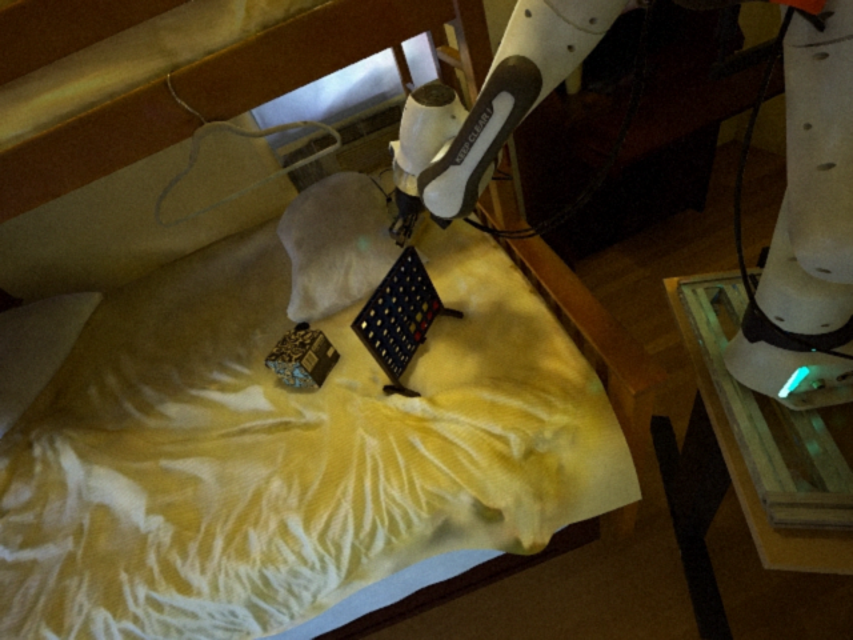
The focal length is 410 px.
**What's the range from the camera to the clothes hanger at (199, 136)? Reply in plain English.**
Maybe 79.2 centimeters.

**distance the white pillow at (351, 244) and the clothes hanger at (199, 136)
Reply in plain English.**
Looks like 53.5 centimeters.

**I'm wondering whether the patterned cube box at (307, 350) is less wide than 7.4 centimeters.**
No.

**Distance of the patterned cube box at (307, 350) from the lens? Reply in plain English.**
It's 104.1 centimeters away.

